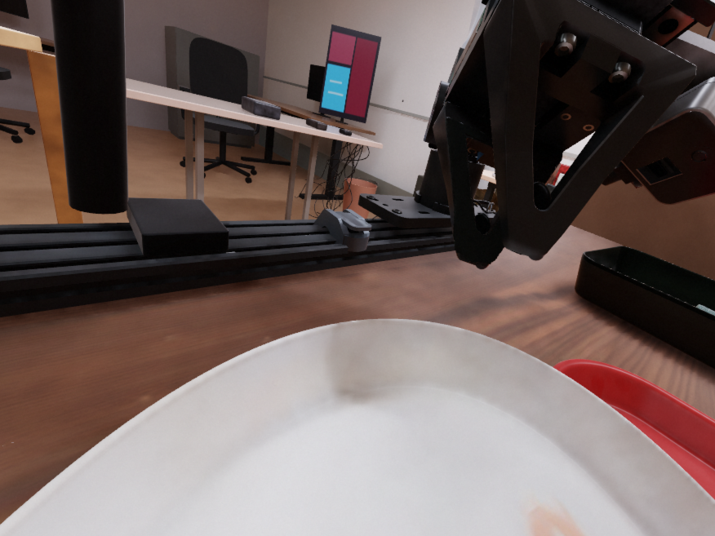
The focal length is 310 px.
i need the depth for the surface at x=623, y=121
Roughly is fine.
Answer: 8 cm
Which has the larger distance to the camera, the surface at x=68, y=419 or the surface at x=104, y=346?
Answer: the surface at x=104, y=346
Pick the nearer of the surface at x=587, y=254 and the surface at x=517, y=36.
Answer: the surface at x=517, y=36
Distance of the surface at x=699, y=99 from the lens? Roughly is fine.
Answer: 9 cm
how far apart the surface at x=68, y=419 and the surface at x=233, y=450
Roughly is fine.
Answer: 7 cm
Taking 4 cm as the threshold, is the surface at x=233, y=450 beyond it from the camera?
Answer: yes
